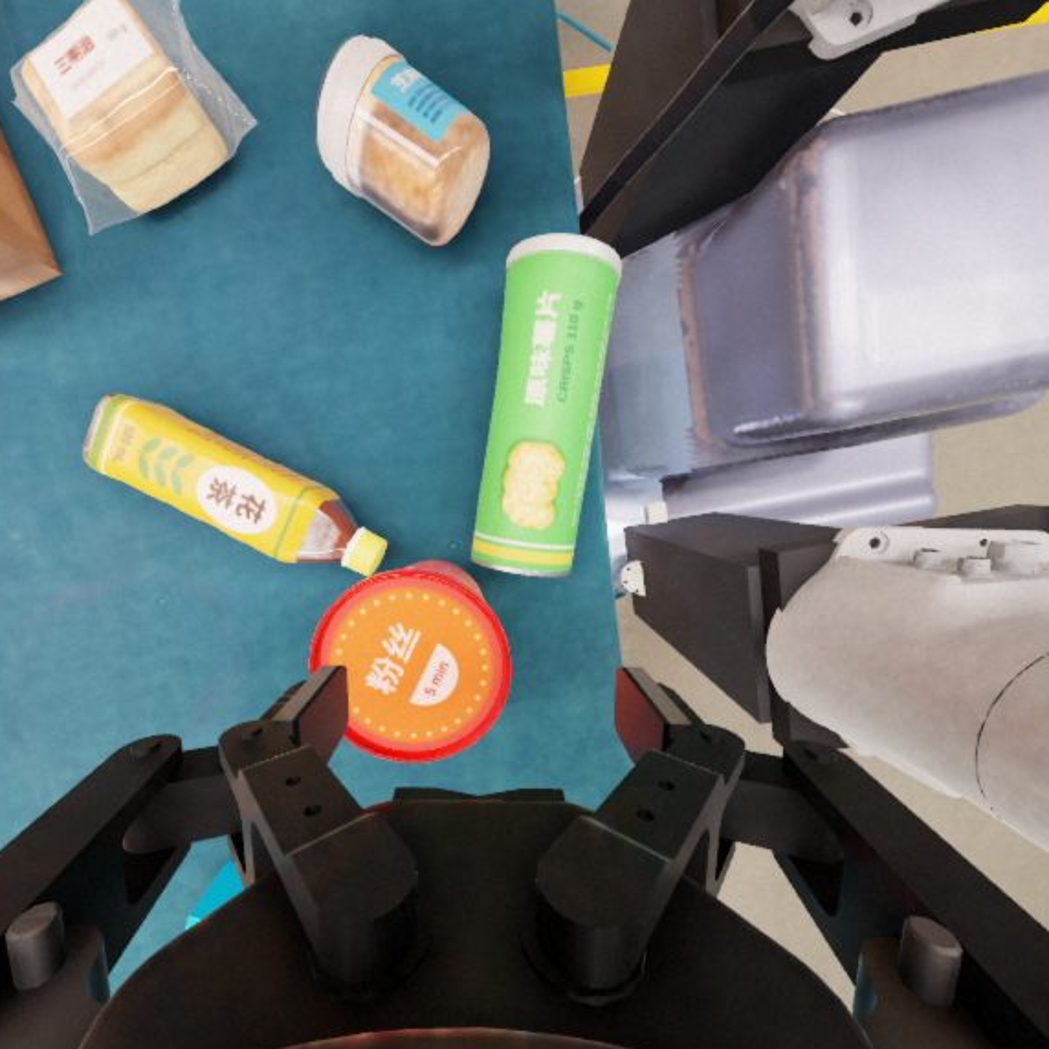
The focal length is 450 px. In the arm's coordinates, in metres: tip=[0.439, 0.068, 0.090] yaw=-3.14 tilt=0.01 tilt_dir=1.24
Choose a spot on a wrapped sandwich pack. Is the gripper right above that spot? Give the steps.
Wrapped sandwich pack: at (147, 105)
Going straight down, the gripper lands at: (482, 603)
Error right in the picture ≈ -0.203 m
Error up in the picture ≈ 0.290 m
Picture right, in the arm's axes = (cos(yaw), sin(yaw)) = (cos(-3.14), sin(-3.14)) = (-1.000, -0.002)
Picture up, in the arm's axes = (-sin(yaw), cos(yaw)) = (0.002, -1.000)
Move = error right × picture right + error up × picture up = -0.203 × (-1.000, -0.002) + 0.290 × (0.002, -1.000) = (0.204, -0.290) m
Target = tip + move = (0.439, 0.068) + (0.204, -0.290) = (0.643, -0.222) m
Length of the move = √(0.204² + (-0.290)²) = 0.355 m
Lined up (within 0.02 m)? 0.355 ≥ 0.02, so no
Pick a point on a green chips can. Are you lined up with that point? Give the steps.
Green chips can: at (547, 303)
Going straight down, the gripper lands at: (482, 603)
Error right in the picture ≈ 0.038 m
Error up in the picture ≈ 0.173 m
Picture right, in the arm's axes = (cos(yaw), sin(yaw)) = (cos(-3.14), sin(-3.14)) = (-1.000, -0.002)
Picture up, in the arm's axes = (-sin(yaw), cos(yaw)) = (0.002, -1.000)
Move = error right × picture right + error up × picture up = 0.038 × (-1.000, -0.002) + 0.173 × (0.002, -1.000) = (-0.038, -0.173) m
Target = tip + move = (0.439, 0.068) + (-0.038, -0.173) = (0.401, -0.105) m
Length of the move = √((-0.038)² + (-0.173)²) = 0.177 m
Lined up (within 0.02 m)? 0.177 ≥ 0.02, so no
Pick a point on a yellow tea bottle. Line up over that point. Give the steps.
Yellow tea bottle: at (156, 464)
Going straight down, the gripper lands at: (482, 603)
Error right in the picture ≈ -0.222 m
Error up in the picture ≈ 0.078 m
Picture right, in the arm's axes = (cos(yaw), sin(yaw)) = (cos(-3.14), sin(-3.14)) = (-1.000, -0.002)
Picture up, in the arm's axes = (-sin(yaw), cos(yaw)) = (0.002, -1.000)
Move = error right × picture right + error up × picture up = -0.222 × (-1.000, -0.002) + 0.078 × (0.002, -1.000) = (0.222, -0.078) m
Target = tip + move = (0.439, 0.068) + (0.222, -0.078) = (0.661, -0.010) m
Length of the move = √(0.222² + (-0.078)²) = 0.235 m
Already lined up (within 0.02 m)? 0.235 ≥ 0.02, so no
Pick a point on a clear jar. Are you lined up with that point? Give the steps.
Clear jar: at (442, 145)
Going straight down, the gripper lands at: (482, 603)
Error right in the picture ≈ -0.024 m
Error up in the picture ≈ 0.257 m
Picture right, in the arm's axes = (cos(yaw), sin(yaw)) = (cos(-3.14), sin(-3.14)) = (-1.000, -0.002)
Picture up, in the arm's axes = (-sin(yaw), cos(yaw)) = (0.002, -1.000)
Move = error right × picture right + error up × picture up = -0.024 × (-1.000, -0.002) + 0.257 × (0.002, -1.000) = (0.025, -0.257) m
Target = tip + move = (0.439, 0.068) + (0.025, -0.257) = (0.464, -0.189) m
Length of the move = √(0.025² + (-0.257)²) = 0.258 m
Lined up (within 0.02 m)? 0.258 ≥ 0.02, so no
